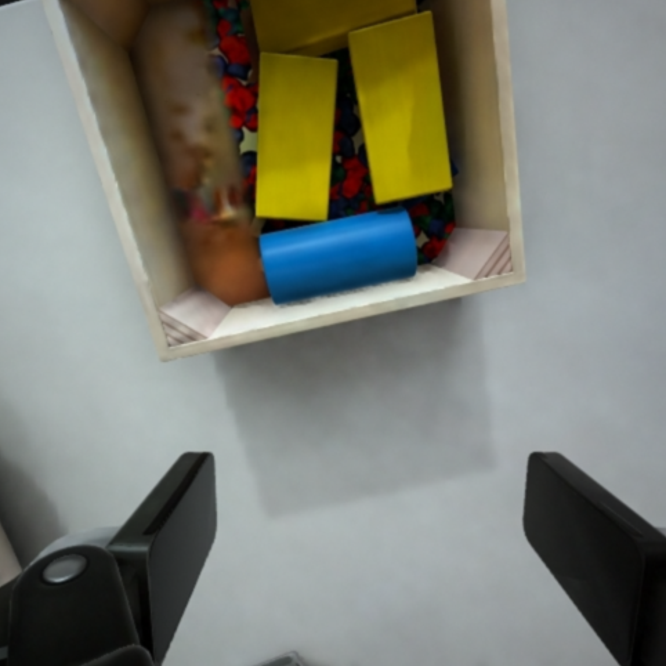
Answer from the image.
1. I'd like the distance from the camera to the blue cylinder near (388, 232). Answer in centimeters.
16.9 centimeters
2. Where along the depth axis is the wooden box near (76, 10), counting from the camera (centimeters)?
13.3 centimeters
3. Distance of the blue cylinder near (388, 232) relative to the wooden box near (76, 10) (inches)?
4.8 inches
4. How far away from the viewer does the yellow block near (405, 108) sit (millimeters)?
160 millimeters
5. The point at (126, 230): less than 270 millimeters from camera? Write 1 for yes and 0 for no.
1
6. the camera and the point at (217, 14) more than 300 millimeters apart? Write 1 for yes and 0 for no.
0
